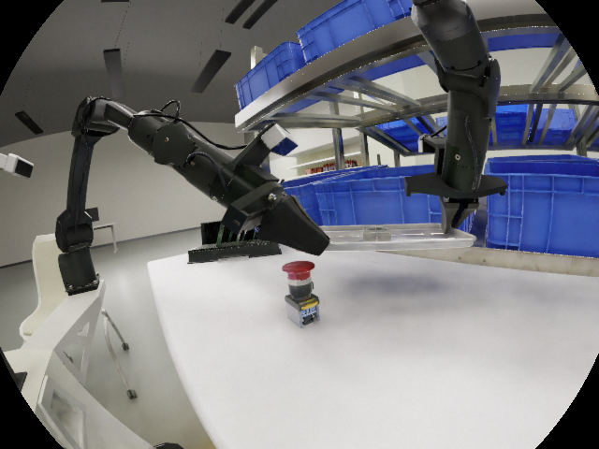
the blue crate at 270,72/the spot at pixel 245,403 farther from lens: The blue crate at 270,72
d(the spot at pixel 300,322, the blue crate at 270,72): 85.5 cm
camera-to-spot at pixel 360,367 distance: 17.4 cm
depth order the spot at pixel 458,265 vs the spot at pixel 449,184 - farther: The spot at pixel 458,265
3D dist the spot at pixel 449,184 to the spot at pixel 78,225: 71.5 cm
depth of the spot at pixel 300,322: 25.1 cm
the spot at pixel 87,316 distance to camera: 29.9 cm
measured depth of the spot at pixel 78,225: 34.1 cm
